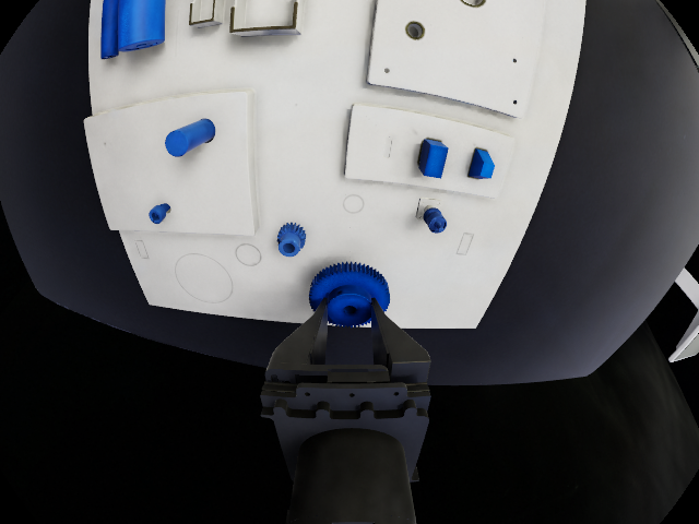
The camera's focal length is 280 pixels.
Prompt: From where the fingers are now, what move reaches the small blue gear at x=294, y=239? Give all three directions. (Unit: centimeters) Return JSON. Count left and down and forward as positive.
Response: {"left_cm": 4.1, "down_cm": -4.8, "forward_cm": 0.7}

